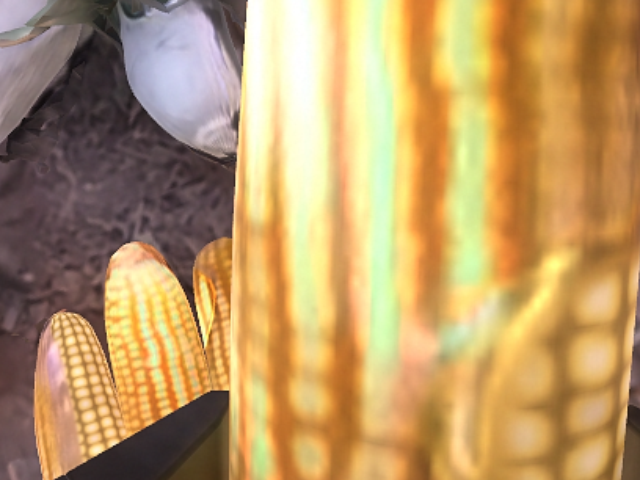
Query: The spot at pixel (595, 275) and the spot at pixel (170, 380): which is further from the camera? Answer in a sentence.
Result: In terms of distance to the camera, between the spot at pixel (595, 275) and the spot at pixel (170, 380) the larger belongs to the spot at pixel (170, 380).
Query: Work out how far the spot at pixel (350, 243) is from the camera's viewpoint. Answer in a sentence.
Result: The range from the camera to the spot at pixel (350, 243) is 7.5 cm.
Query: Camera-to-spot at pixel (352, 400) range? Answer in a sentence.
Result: From the viewpoint of this photo, the spot at pixel (352, 400) is 7.7 cm away.
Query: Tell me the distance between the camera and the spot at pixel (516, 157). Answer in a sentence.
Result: The distance from the camera to the spot at pixel (516, 157) comes out to 7.1 cm.
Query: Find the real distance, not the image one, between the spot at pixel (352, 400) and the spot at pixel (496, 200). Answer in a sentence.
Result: Between the spot at pixel (352, 400) and the spot at pixel (496, 200), the distance is 2.6 cm.
